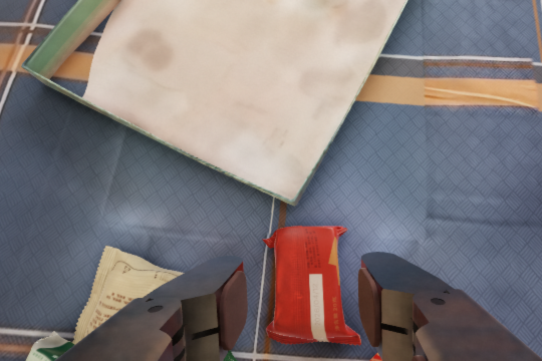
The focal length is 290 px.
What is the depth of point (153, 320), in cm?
10.1
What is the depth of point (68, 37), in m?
0.243
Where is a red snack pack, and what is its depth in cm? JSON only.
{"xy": [320, 318], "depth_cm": 18.4}
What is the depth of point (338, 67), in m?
0.252
